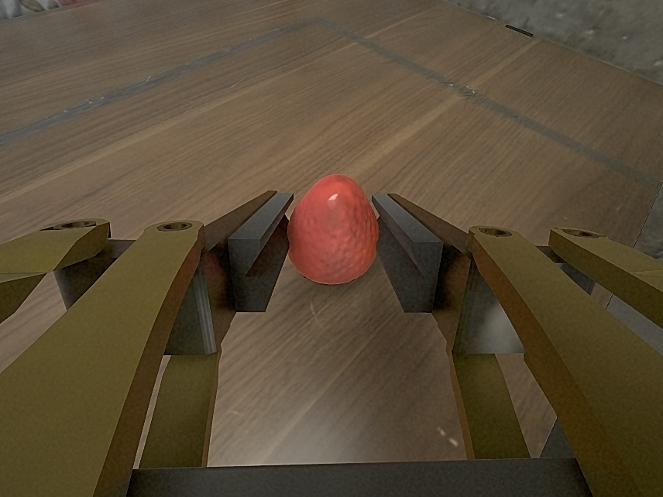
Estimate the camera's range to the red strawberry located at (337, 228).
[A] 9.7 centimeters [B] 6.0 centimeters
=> [A] 9.7 centimeters
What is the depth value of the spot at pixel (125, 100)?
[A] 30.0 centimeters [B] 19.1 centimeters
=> [A] 30.0 centimeters
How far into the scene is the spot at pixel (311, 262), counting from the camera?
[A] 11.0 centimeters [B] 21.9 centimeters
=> [A] 11.0 centimeters
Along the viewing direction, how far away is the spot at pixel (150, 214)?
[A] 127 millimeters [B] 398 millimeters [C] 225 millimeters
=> [C] 225 millimeters
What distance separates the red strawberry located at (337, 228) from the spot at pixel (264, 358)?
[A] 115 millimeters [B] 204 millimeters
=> [A] 115 millimeters
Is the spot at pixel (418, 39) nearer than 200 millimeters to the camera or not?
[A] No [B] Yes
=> [A] No
